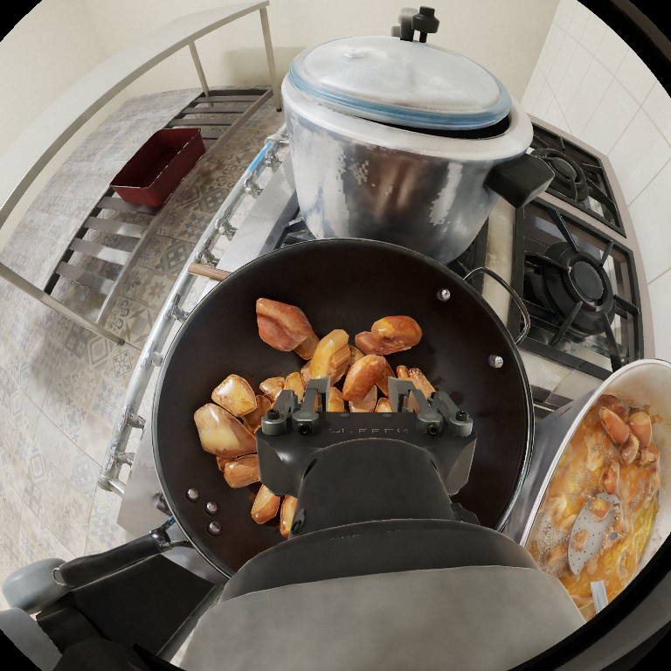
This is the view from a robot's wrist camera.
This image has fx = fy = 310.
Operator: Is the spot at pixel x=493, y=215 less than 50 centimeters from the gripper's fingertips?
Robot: Yes.
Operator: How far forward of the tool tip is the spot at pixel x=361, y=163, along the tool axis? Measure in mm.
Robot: ~6 millimeters.
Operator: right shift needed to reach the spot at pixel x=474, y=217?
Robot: Yes.
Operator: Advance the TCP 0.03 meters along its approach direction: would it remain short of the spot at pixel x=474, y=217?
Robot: Yes.
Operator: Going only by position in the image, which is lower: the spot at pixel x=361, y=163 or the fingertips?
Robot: The fingertips.
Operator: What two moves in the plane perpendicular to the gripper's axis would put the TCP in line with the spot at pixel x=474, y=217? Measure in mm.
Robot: Right by 121 millimeters, up by 145 millimeters.
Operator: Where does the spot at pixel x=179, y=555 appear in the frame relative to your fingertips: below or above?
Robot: Below.
